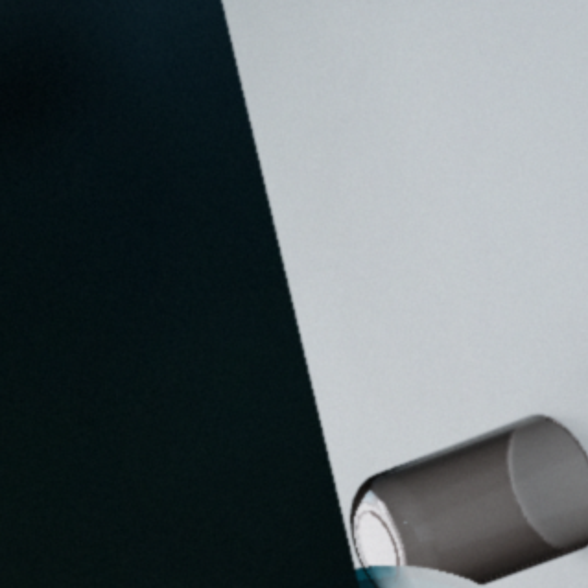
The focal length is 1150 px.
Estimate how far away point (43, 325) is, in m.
1.743
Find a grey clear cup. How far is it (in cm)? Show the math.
Position in the image: (448, 496)
Edges: (451, 446), (499, 578)
Span in the image = √((499 − 451)² + (578 − 446)²) = 140 px
Real span ≈ 6.3 cm
Depth = focal length × real span / span in the image = 1150 × 6.3 / 140 = 51.8 cm
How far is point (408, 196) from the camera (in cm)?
60.6
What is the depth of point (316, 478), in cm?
198.9
